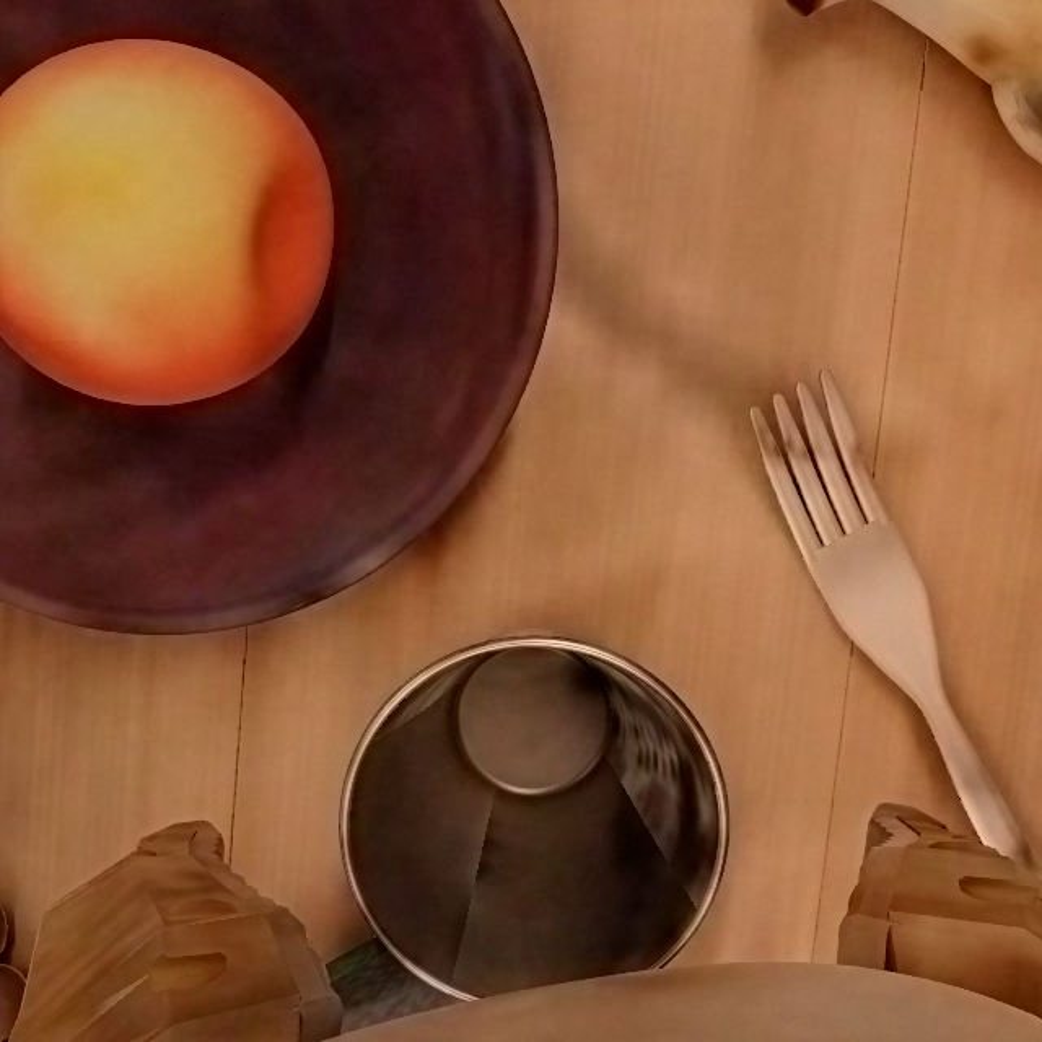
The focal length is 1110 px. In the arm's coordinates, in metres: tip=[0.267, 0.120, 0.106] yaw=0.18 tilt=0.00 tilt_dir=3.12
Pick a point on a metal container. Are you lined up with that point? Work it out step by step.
Metal container: pixel (541, 779)
Where the gripper would land: (528, 718)
Gap right in the image ≈ 0.003 m
Gap up in the image ≈ -0.016 m
Image right, in the arm's axes = (cos(yaw), sin(yaw)) = (cos(0.18), sin(0.18)) = (0.984, 0.179)
Image up, in the arm's axes = (-sin(yaw), cos(yaw)) = (-0.179, 0.984)
Move = gap right × image right + gap up × image up = 0.003 × (0.984, 0.179) + (-0.016) × (-0.179, 0.984) = (0.006, -0.015) m
Target = tip + move = (0.267, 0.120) + (0.006, -0.015) = (0.273, 0.105) m
Length of the move = √(0.006² + (-0.015)²) = 0.016 m
Lined up (within 0.02 m)? 0.016 < 0.02, so yes
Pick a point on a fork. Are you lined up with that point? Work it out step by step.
Fork: pixel (850, 582)
Where the gripper would land: (528, 718)
Gap right in the image ≈ 0.078 m
Gap up in the image ≈ 0.034 m
Image right, in the arm's axes = (cos(yaw), sin(yaw)) = (cos(0.18), sin(0.18)) = (0.984, 0.179)
Image up, in the arm's axes = (-sin(yaw), cos(yaw)) = (-0.179, 0.984)
Move = gap right × image right + gap up × image up = 0.078 × (0.984, 0.179) + 0.034 × (-0.179, 0.984) = (0.071, 0.047) m
Target = tip + move = (0.267, 0.120) + (0.071, 0.047) = (0.338, 0.167) m
Length of the move = √(0.071² + 0.047²) = 0.085 m
Lined up (within 0.02 m)? 0.085 ≥ 0.02, so no
